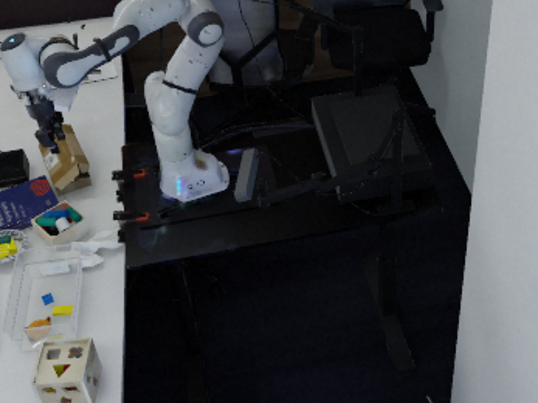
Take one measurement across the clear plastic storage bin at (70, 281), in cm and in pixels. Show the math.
True span ≈ 20.9 cm
Opposite edges: (8, 293), (80, 300)
Span in pixels = √((80 − 8)² + (300 − 293)²) = 72 px
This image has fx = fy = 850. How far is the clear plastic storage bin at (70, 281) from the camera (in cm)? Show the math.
Depth = focal length × true span ÷ span in pixels = 850 × 20.9 ÷ 72 = 246.7 cm
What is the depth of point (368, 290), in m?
3.669
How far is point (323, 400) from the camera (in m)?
3.255
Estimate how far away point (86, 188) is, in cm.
304.9
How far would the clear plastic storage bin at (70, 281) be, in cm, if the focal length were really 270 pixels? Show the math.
Depth = focal length × true span ÷ span in pixels = 270 × 20.9 ÷ 72 = 78.4 cm
